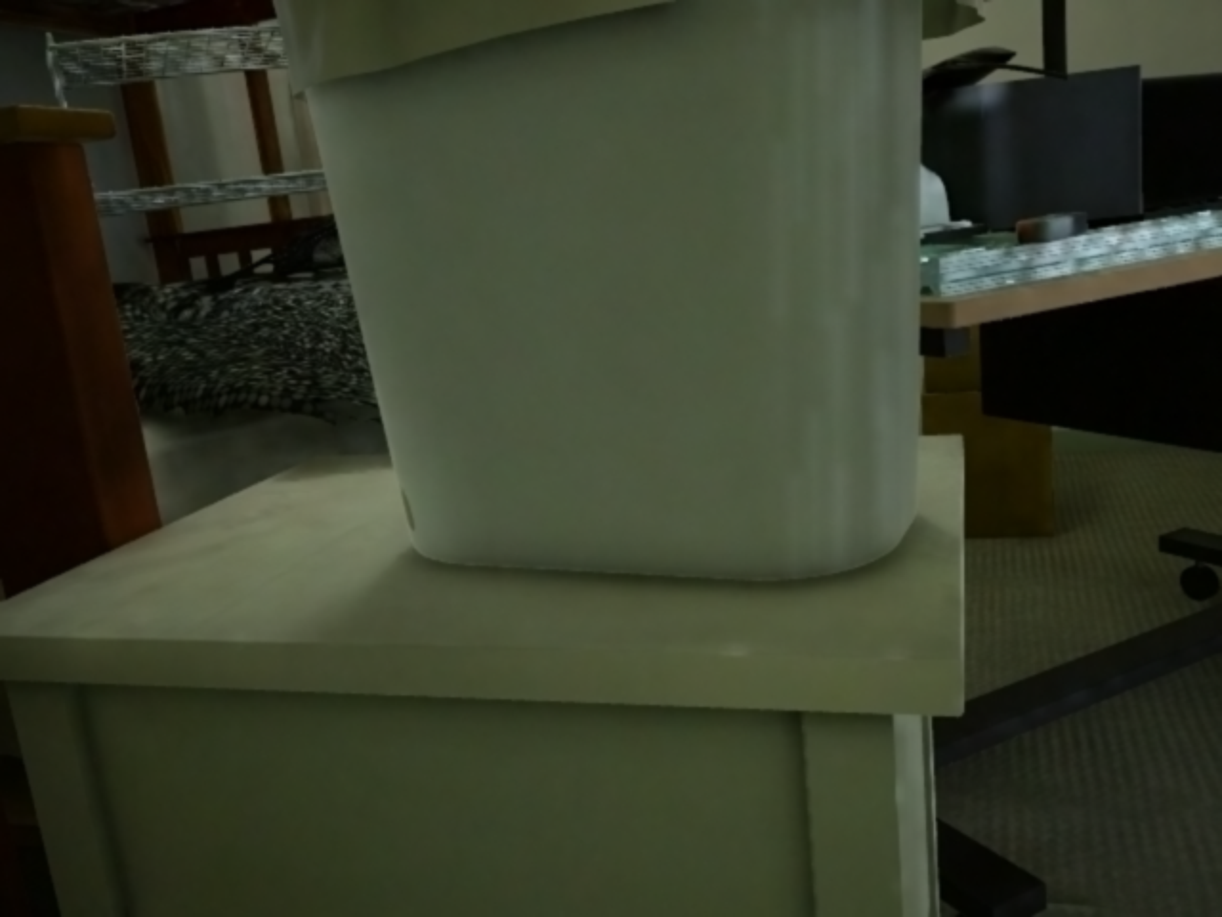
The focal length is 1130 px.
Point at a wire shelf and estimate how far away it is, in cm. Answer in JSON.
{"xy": [279, 184], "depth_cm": 161.1}
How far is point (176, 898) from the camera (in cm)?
48.2
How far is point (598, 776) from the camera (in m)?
0.406
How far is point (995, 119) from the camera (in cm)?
126.2
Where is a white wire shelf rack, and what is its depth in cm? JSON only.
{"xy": [58, 71], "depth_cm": 150.0}
